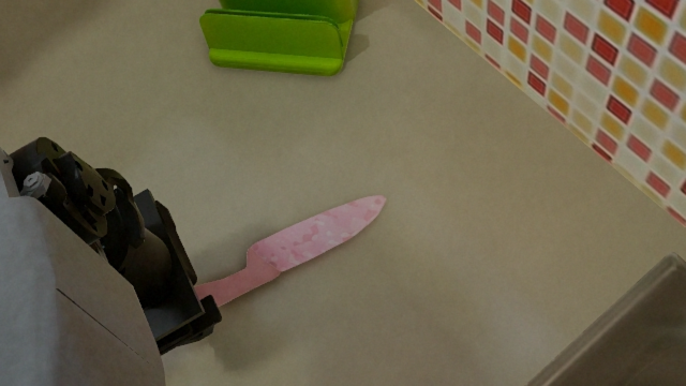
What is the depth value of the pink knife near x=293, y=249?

Approximately 59.4 cm.

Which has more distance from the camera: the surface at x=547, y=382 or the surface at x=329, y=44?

The surface at x=329, y=44.

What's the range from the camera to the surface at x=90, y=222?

Approximately 37.2 cm.

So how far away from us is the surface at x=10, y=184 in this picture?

Approximately 32.9 cm.

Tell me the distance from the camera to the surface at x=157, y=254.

Approximately 46.6 cm.

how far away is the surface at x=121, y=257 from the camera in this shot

Approximately 42.2 cm.

